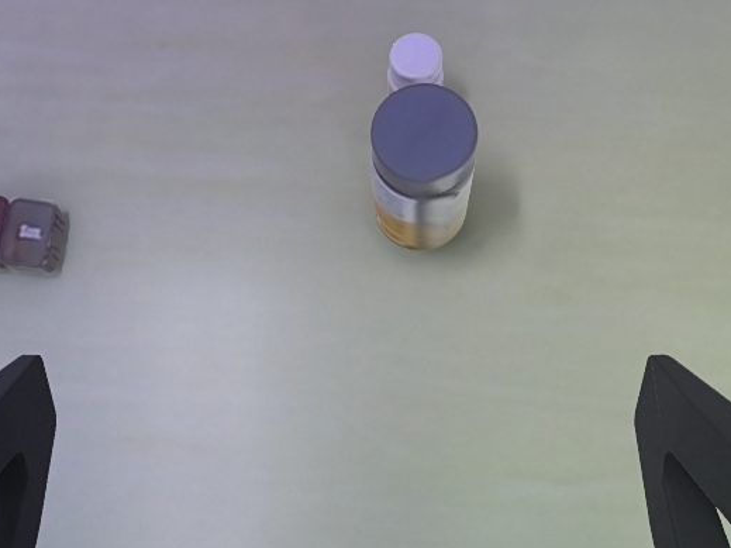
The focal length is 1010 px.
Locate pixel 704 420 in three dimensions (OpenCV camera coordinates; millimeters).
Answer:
(42, 18, 127)

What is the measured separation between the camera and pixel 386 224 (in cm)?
56.5

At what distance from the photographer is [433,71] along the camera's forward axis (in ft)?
1.800

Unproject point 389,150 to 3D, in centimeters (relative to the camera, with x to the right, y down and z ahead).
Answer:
(1.2, -6.0, 49.0)

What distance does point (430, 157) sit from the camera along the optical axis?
0.489 m

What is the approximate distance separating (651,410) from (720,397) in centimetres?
1.7

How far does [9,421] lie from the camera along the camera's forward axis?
13.5 cm

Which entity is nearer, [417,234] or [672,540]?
[672,540]

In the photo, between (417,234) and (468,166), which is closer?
(468,166)

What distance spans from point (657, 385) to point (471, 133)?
356mm

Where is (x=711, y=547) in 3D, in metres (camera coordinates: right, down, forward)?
(0.047, 0.037, 0.138)

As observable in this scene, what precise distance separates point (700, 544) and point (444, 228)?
1.388ft

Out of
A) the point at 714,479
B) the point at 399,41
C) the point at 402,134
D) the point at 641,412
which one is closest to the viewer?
the point at 714,479

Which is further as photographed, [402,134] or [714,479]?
[402,134]

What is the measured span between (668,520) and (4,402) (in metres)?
0.092

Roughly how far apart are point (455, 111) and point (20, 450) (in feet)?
1.249

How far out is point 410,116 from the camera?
49.5 cm

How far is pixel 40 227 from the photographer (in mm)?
577

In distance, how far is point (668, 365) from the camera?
0.473ft

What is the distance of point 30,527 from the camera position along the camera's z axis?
0.144 metres

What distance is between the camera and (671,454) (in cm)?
14.2

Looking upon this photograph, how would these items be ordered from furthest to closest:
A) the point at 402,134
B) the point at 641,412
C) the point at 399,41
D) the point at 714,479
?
the point at 399,41 > the point at 402,134 > the point at 641,412 > the point at 714,479

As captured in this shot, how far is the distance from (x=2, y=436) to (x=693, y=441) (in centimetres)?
9.0
